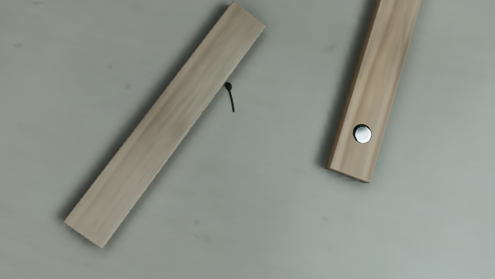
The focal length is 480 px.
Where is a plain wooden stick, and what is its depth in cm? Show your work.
Pixel: (127, 181)
Opposite edges: (82, 235), (249, 12)
Apparent size = √((249 - 82)² + (235 - 12)²) = 279 px
True size ≈ 10.9 cm
Distance from the camera = focal length × true size / apparent size = 480 × 10.9 / 279 = 18.8 cm
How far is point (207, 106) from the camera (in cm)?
19.6
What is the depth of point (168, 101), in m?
0.190
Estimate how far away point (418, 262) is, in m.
0.194
